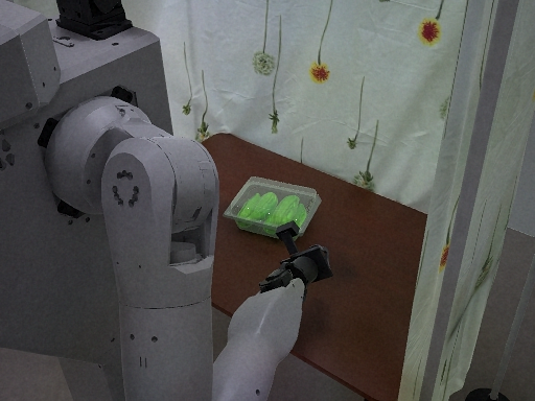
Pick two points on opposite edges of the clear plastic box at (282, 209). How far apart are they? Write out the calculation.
True size ≈ 21.2 cm
Edges: (234, 198), (312, 217)
Size in pixels = √((312 − 234)² + (217 − 198)²) = 80 px
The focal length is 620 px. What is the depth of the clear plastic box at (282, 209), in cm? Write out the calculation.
Depth = focal length × true size / size in pixels = 620 × 21.2 / 80 = 164.3 cm
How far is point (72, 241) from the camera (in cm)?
84.6
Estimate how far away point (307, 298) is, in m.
1.460
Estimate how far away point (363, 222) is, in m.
1.675
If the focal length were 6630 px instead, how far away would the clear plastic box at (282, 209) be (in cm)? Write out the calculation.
Depth = focal length × true size / size in pixels = 6630 × 21.2 / 80 = 1757.0 cm
